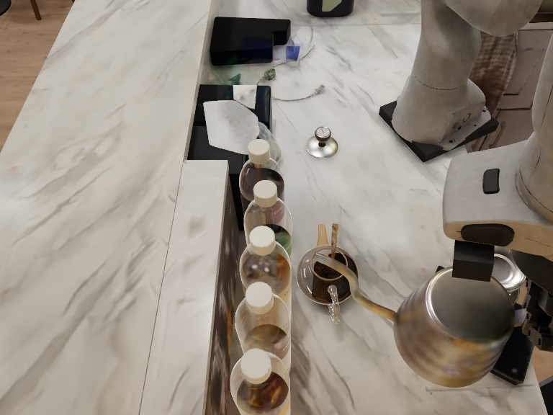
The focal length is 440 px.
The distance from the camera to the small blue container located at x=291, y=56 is 45 in.
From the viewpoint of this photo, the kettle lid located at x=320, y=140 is 38 in away.
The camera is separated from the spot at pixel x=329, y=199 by 36 in.
